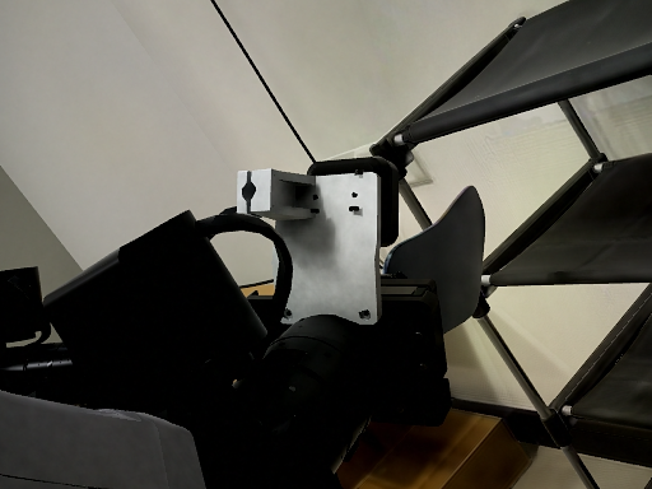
the black shoe rack located at (581, 217) depth value: 33.6 inches
point (581, 466) depth value: 35.5 inches
point (369, 273) depth value: 14.1 inches
point (343, 210) depth value: 14.4 inches
point (456, 219) depth value: 23.2 inches
point (269, 376) depth value: 12.8 inches
camera-to-point (431, 339) distance: 14.5 inches
point (345, 318) distance to camera: 14.7 inches
